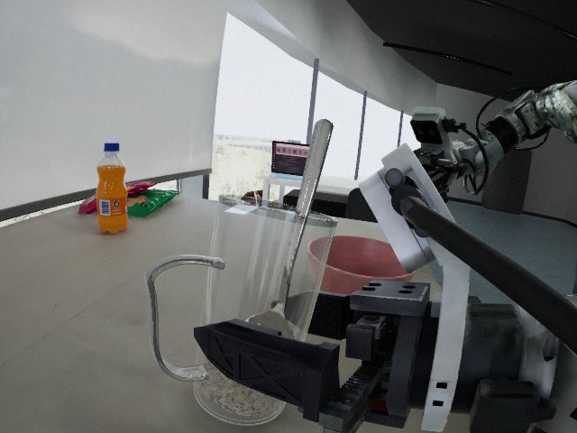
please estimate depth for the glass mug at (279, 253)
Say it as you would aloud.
one hundred twenty-nine millimetres
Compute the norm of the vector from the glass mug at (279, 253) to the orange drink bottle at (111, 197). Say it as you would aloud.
four hundred thirty-seven millimetres
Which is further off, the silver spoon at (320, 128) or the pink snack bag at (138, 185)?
the pink snack bag
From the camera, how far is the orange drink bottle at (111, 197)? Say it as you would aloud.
four hundred forty-six millimetres
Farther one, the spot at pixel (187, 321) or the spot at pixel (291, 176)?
the spot at pixel (291, 176)
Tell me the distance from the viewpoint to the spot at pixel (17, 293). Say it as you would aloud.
two hundred thirty-six millimetres
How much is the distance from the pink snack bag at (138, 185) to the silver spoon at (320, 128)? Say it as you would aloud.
six hundred ten millimetres
